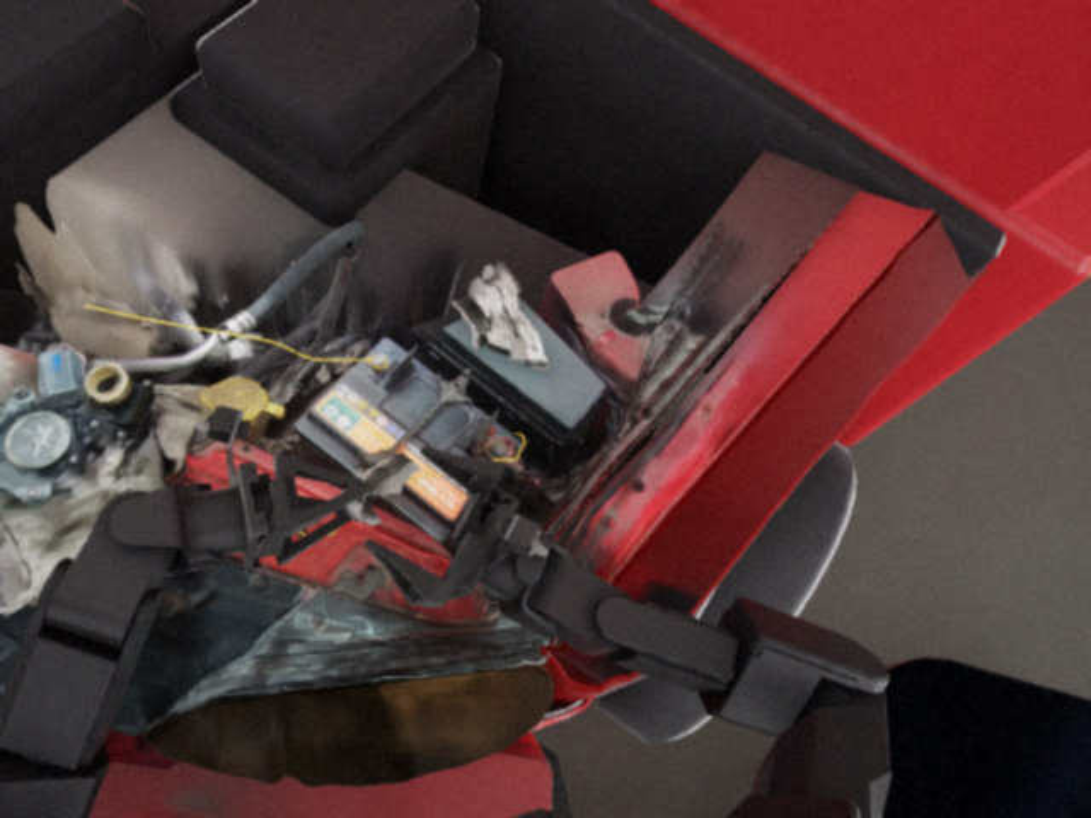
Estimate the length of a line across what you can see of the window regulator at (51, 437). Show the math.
Physical span ≈ 16.4 cm
Edge pixels: (5, 492), (113, 363)
Span in pixels = √((113 − 5)² + (492 − 363)²) = 168 px
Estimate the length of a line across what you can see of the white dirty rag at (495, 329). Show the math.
Physical span ≈ 7.4 cm
Edge pixels: (472, 341), (523, 315)
Span in pixels = √((523 − 472)² + (341 − 315)²) = 57 px
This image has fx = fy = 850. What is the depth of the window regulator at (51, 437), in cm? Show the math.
Depth = focal length × physical span ÷ span in pixels = 850 × 16.4 ÷ 168 = 83.0 cm
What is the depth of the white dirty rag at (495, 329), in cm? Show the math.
Depth = focal length × physical span ÷ span in pixels = 850 × 7.4 ÷ 57 = 110.4 cm
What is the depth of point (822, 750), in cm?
69.2
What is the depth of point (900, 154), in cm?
125.4
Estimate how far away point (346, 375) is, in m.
1.044
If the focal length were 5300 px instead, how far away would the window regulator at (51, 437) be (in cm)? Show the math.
Depth = focal length × physical span ÷ span in pixels = 5300 × 16.4 ÷ 168 = 517.4 cm
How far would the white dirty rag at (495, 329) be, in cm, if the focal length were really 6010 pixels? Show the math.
Depth = focal length × physical span ÷ span in pixels = 6010 × 7.4 ÷ 57 = 780.2 cm
